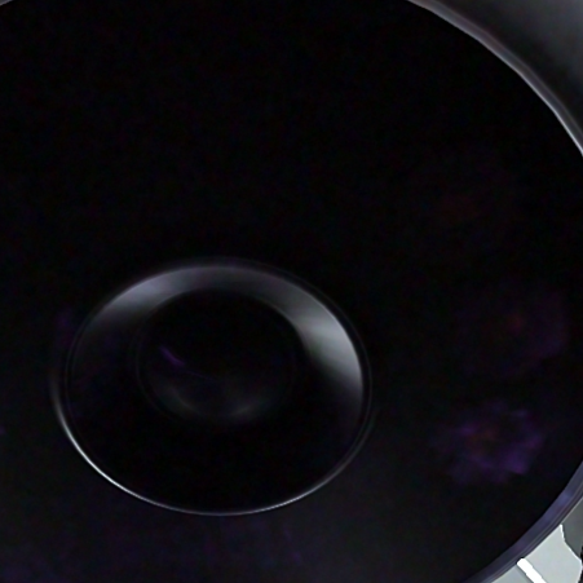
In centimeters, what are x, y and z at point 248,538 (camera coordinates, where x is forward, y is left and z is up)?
(6.8, 0.4, -2.3)

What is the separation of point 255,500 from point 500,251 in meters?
0.030

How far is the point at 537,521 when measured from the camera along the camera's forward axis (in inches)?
2.71

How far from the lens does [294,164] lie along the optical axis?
52mm

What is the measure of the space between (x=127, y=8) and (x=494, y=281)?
0.032 m

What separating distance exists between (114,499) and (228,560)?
1.3cm

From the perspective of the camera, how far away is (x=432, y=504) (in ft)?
0.221

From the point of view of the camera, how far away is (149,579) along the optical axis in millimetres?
70

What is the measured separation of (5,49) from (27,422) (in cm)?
3.0

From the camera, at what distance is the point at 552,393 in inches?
2.45

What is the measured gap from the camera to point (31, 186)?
51mm

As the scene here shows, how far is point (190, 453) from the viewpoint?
6.6 cm

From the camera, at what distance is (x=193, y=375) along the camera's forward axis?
61mm

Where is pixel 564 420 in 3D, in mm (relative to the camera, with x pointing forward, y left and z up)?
(63, -23, -11)

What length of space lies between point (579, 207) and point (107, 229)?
0.034 meters

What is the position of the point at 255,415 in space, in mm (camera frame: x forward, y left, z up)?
(65, 3, -11)

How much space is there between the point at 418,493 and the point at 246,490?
0.015 m

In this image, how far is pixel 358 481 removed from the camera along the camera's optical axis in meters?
0.066
